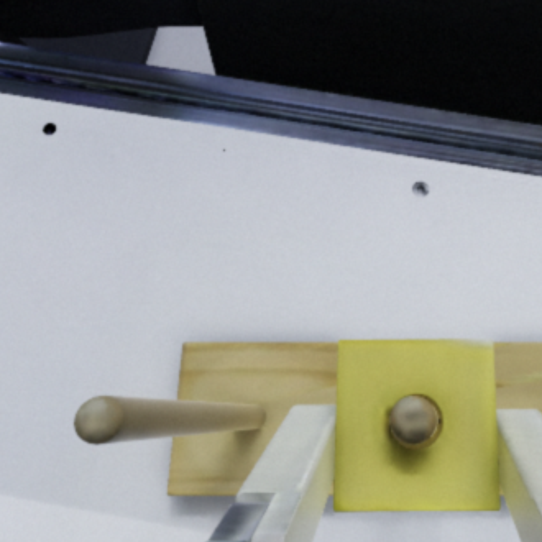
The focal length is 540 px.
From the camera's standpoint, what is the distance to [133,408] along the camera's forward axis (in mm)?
180

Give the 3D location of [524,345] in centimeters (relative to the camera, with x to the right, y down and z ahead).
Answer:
(15.3, 4.5, 29.4)

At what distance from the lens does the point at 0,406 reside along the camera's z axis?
38.9 centimetres

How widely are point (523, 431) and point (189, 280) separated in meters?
0.267

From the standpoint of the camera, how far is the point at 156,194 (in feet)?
1.316

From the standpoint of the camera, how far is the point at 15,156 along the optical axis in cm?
43.5

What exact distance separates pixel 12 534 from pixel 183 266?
182 mm

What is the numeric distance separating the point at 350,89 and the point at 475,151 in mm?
210

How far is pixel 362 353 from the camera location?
168 mm

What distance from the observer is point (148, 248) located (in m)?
0.392

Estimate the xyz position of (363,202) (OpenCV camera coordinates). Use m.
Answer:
(0.067, -0.047, 0.362)

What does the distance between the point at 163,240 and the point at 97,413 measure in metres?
0.230

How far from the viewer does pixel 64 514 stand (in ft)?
1.184

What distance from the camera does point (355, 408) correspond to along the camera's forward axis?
16.4 centimetres
